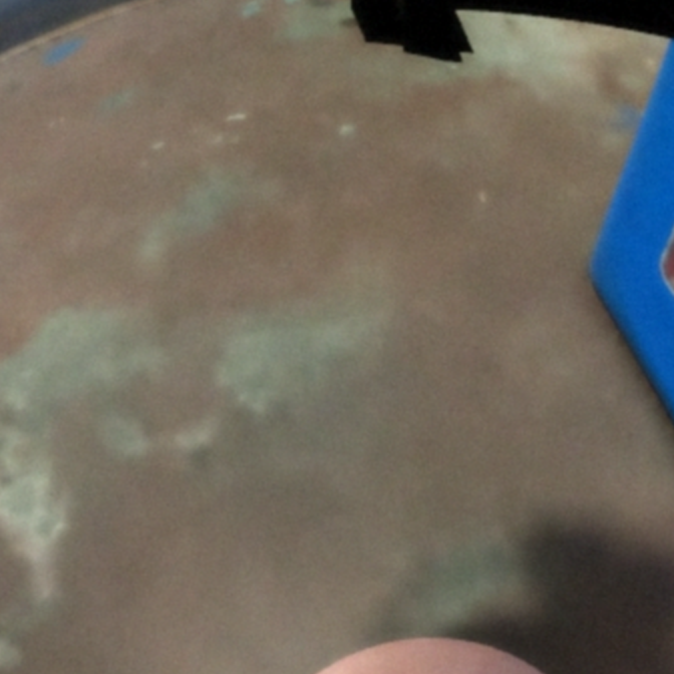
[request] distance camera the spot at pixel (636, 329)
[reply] 34.3 centimeters.
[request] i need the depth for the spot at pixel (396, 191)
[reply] 46.1 centimeters.
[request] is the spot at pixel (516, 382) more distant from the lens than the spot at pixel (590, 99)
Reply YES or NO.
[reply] NO.
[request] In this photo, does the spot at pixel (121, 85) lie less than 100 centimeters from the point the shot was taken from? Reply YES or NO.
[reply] YES.
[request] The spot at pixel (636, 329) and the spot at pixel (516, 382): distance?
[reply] 8.8 centimeters.
